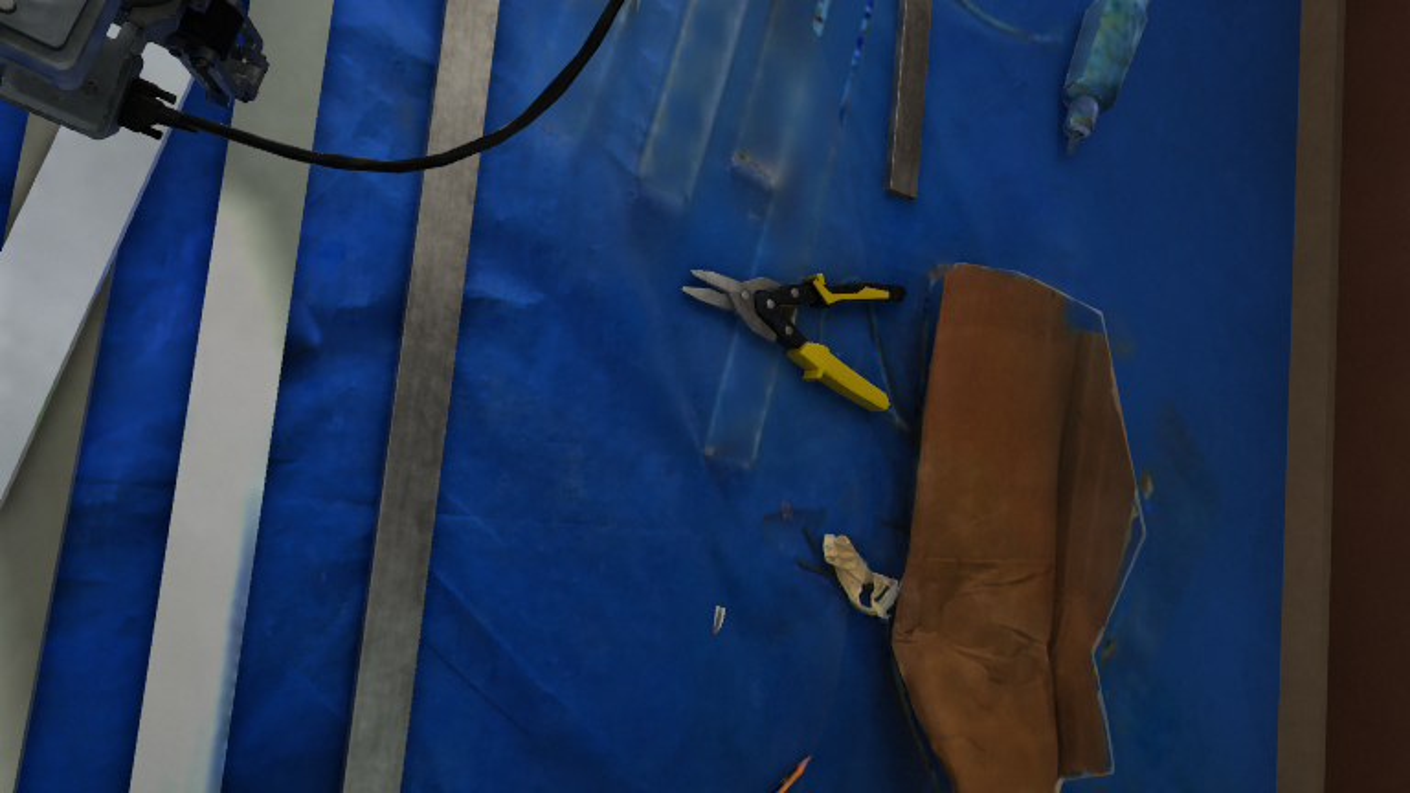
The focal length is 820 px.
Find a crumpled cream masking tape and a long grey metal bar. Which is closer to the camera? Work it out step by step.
Crumpled cream masking tape: pixel (863, 586), depth ≈ 80.0 cm
Long grey metal bar: pixel (450, 241), depth ≈ 59.6 cm
Comparison: 59.6 < 80.0
Closer to the camera: long grey metal bar
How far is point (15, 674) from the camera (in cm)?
45.6
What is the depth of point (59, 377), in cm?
46.7
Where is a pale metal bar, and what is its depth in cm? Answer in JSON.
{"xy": [245, 235], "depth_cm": 52.4}
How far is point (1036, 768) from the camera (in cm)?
80.9
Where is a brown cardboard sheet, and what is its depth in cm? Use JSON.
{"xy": [1040, 505], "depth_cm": 86.4}
